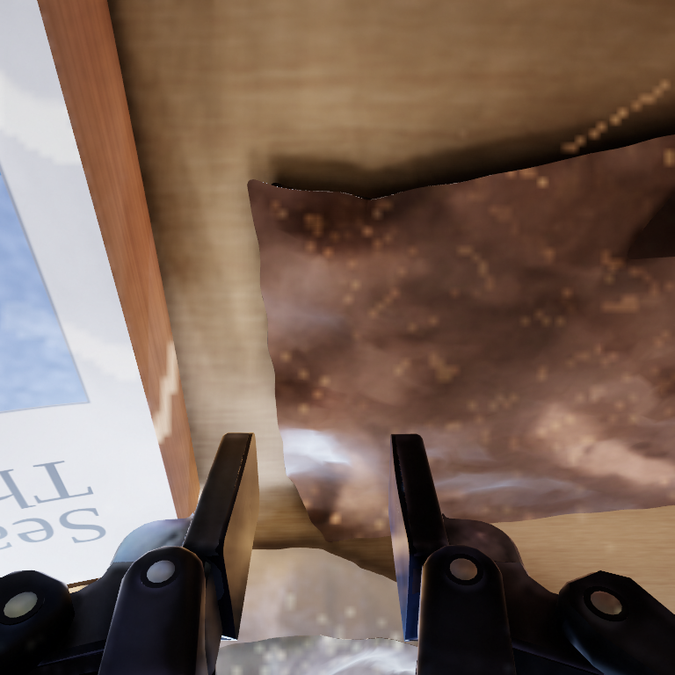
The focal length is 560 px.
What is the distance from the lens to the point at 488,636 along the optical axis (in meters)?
0.07

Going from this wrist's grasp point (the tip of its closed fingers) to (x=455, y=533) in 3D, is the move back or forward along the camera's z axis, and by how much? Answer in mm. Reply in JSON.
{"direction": "back", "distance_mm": 32}

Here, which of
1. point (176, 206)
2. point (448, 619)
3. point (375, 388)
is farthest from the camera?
point (375, 388)

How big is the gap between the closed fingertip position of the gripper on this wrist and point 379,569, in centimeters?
9.5

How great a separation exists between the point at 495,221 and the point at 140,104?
6.1cm

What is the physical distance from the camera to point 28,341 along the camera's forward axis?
0.09 meters

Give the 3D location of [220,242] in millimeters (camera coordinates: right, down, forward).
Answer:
(-22, -18, 104)

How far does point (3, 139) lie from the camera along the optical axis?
6.6 centimetres

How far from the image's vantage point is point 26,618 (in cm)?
7.6

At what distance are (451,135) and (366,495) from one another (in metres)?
0.10

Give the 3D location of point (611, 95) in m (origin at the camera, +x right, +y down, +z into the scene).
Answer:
(0.043, -0.038, 0.087)

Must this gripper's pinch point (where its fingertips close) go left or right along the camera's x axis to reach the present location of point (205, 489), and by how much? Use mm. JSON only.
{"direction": "left", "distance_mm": 21}

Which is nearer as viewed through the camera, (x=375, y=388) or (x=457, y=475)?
(x=375, y=388)

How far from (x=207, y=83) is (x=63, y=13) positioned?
0.02 m

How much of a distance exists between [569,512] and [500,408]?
58 mm

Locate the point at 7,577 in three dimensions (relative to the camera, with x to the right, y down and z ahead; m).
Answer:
(-0.048, 0.035, 0.082)

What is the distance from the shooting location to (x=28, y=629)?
74 mm

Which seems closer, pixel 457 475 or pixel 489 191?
pixel 489 191

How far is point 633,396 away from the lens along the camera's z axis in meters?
0.13

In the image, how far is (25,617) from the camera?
0.08 meters

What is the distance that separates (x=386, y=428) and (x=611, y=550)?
120mm

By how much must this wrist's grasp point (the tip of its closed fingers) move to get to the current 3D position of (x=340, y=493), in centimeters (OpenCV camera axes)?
(0.4, 1.4, 2.8)

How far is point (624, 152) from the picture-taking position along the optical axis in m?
0.09

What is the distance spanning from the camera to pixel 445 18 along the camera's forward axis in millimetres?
79

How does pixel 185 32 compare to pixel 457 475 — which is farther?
pixel 457 475

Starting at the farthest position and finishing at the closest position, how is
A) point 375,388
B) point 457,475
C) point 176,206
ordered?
1. point 457,475
2. point 375,388
3. point 176,206

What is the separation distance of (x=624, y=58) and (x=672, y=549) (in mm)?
182
